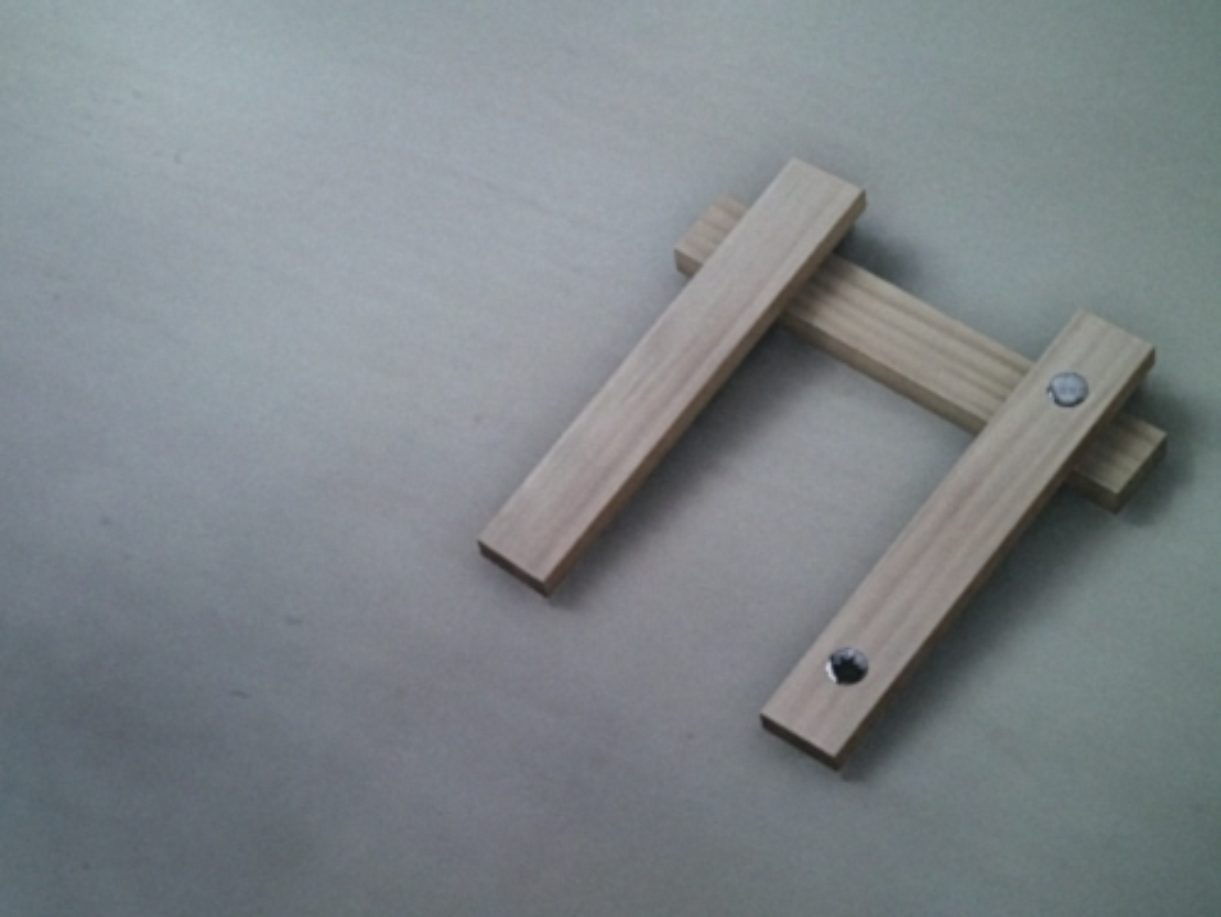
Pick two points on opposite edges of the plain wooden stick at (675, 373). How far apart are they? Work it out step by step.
Physical size ≈ 1.9 cm
Edges: (638, 343), (708, 400)
Size in the image = √((708 − 638)² + (400 − 343)²) = 90 px
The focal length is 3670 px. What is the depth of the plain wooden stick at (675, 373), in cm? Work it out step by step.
Depth = focal length × physical size ÷ size in the image = 3670 × 1.9 ÷ 90 = 77.5 cm
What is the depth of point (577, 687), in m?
0.710
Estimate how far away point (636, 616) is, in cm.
71.8
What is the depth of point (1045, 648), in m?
0.704
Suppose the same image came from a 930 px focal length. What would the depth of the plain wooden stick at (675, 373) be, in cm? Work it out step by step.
Depth = focal length × physical size ÷ size in the image = 930 × 1.9 ÷ 90 = 19.6 cm
